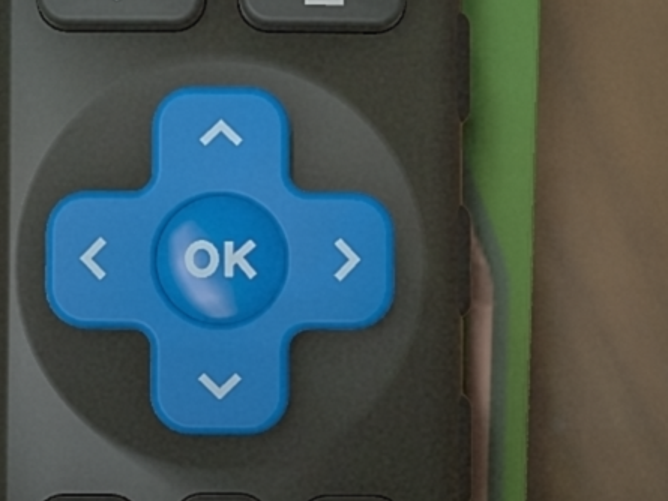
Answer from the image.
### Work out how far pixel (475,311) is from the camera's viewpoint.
129mm

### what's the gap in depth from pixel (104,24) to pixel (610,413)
80mm

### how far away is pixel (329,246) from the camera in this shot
108mm

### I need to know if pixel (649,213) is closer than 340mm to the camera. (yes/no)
yes

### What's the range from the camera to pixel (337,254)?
108mm

